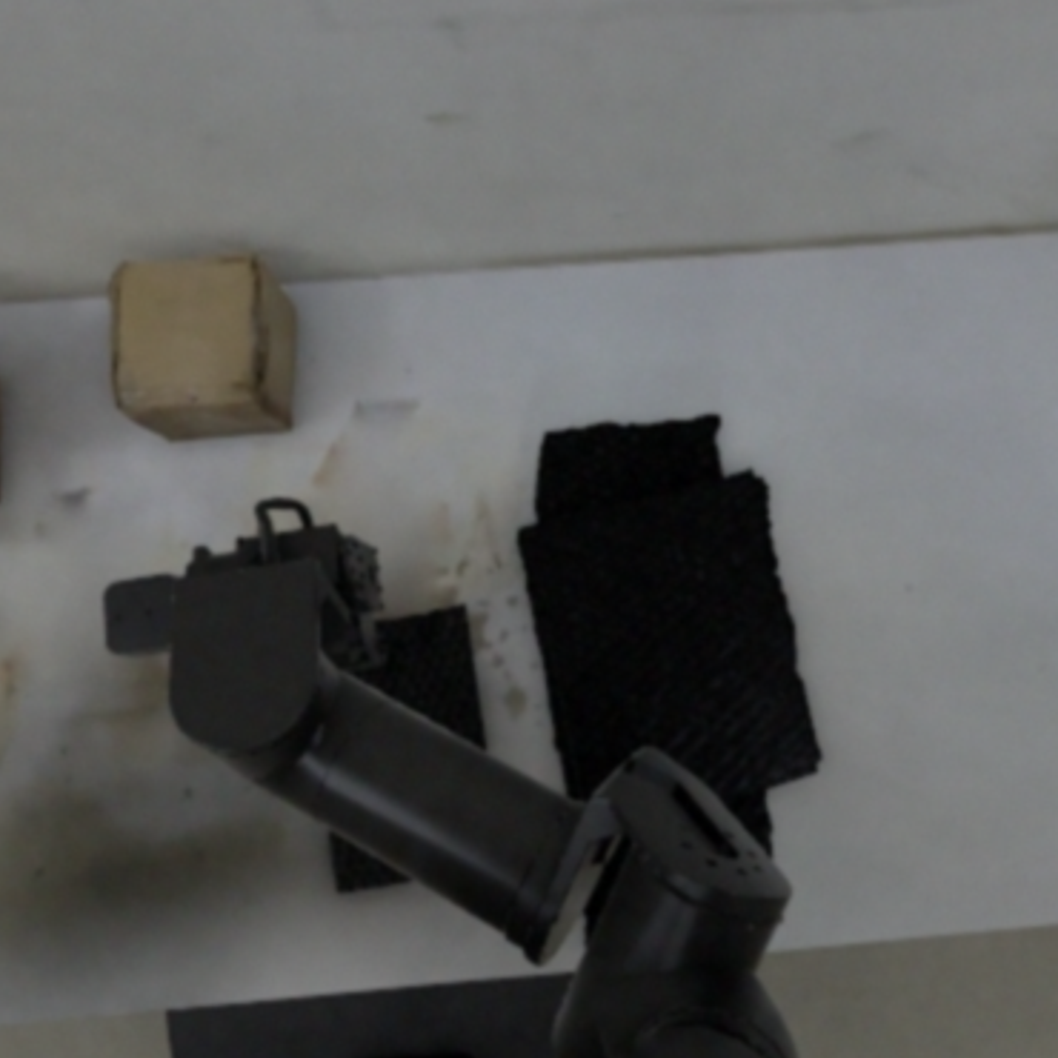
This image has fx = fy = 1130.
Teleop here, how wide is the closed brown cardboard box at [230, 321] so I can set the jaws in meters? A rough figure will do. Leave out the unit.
0.15
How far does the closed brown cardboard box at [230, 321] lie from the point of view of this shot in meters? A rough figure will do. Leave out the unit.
0.91
